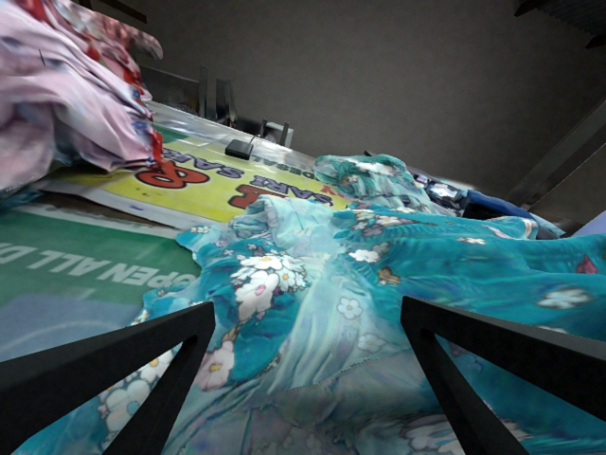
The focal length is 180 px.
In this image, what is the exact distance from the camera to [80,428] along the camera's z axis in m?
0.08

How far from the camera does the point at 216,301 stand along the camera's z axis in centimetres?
11.8

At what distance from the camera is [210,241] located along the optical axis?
21.9cm

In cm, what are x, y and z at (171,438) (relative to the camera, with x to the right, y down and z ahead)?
(-6.7, 10.8, 9.4)

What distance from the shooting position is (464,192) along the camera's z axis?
32.47 inches

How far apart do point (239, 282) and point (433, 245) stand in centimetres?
12.5

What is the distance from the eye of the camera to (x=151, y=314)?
0.410ft

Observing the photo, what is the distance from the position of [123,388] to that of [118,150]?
0.34 m

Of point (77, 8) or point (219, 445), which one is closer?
point (219, 445)

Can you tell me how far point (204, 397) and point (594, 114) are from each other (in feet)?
4.80

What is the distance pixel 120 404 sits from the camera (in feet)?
0.26

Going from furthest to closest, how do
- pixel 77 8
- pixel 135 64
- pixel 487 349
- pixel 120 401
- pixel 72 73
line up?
pixel 135 64 > pixel 77 8 > pixel 72 73 > pixel 120 401 > pixel 487 349

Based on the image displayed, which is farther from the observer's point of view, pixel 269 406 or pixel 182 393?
pixel 269 406

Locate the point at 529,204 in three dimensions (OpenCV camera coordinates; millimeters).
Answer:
(1085, -111, 880)

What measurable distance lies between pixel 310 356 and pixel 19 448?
13.0 cm

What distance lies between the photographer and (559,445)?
87mm

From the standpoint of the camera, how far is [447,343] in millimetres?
84

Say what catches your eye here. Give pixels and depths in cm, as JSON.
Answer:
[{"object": "blue cloth", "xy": [485, 205], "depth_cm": 56.8}, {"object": "small black box", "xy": [237, 146], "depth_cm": 54.6}]
